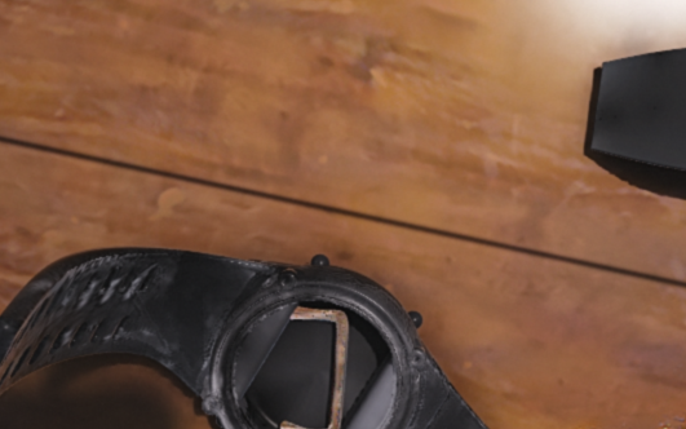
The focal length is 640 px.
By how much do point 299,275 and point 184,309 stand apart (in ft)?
0.081

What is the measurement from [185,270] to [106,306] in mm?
17

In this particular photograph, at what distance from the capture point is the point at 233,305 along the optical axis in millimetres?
139

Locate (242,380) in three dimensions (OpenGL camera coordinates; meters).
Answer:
(-0.022, -0.036, -0.141)

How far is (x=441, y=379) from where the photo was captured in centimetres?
13.8

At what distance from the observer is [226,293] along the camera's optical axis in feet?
0.455

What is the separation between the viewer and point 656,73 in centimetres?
13.3

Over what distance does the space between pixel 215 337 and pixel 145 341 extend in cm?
1.4

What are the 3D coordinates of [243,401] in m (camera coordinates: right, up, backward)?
(-0.022, -0.042, -0.146)

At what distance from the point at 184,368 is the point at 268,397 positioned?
0.020 metres

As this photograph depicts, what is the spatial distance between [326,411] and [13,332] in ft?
0.270

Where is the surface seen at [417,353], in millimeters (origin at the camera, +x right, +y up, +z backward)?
(16, -30, -135)

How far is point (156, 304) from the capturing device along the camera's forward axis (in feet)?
0.437

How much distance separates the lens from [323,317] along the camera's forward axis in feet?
0.464

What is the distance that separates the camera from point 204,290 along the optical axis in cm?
13.8

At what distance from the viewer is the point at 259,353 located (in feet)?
0.460

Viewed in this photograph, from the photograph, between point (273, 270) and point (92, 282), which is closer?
point (92, 282)

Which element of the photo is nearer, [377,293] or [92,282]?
[92,282]

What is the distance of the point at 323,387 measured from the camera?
147 mm

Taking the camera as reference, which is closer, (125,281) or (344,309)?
(125,281)
